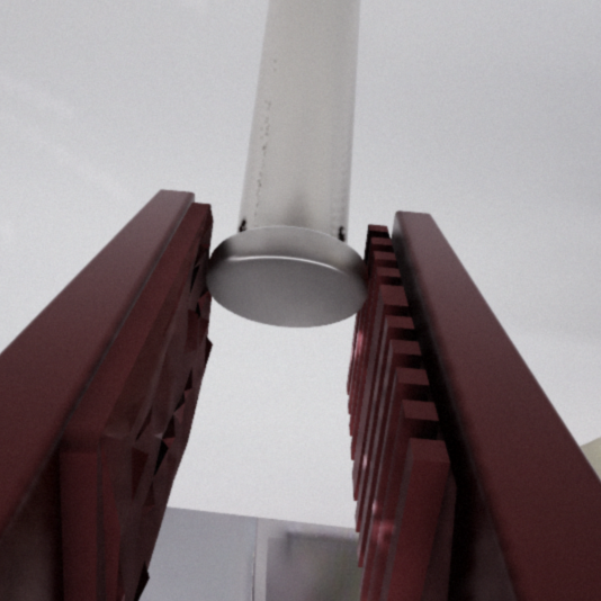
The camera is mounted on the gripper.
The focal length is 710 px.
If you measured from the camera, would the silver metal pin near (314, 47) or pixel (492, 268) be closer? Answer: The closer one is the silver metal pin near (314, 47).
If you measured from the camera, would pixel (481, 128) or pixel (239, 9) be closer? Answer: The closer one is pixel (239, 9).
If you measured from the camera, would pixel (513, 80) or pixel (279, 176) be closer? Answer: The closer one is pixel (279, 176).
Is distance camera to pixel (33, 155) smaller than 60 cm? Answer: yes
